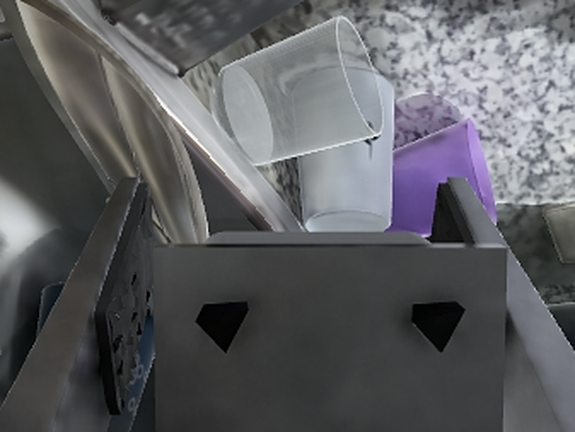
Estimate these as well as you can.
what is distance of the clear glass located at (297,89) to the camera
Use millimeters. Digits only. 438
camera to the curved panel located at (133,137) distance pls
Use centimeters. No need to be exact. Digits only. 25
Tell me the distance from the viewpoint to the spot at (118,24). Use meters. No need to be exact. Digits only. 0.37
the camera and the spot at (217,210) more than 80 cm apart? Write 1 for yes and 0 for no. 0
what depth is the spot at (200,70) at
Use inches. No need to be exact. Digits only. 18
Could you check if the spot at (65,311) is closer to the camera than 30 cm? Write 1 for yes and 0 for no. 1
